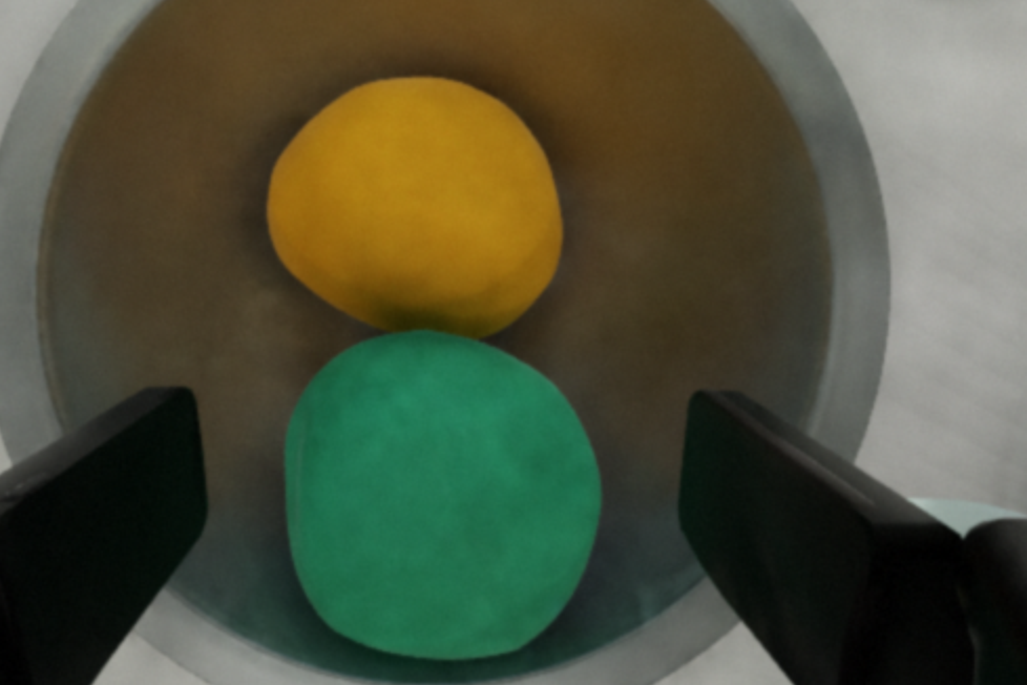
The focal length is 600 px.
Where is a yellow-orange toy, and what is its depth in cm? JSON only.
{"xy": [437, 190], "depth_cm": 10.7}
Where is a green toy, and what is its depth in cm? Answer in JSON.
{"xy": [444, 509], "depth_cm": 9.5}
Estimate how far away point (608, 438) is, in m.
0.149
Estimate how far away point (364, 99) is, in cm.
11.4
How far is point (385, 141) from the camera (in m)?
0.108
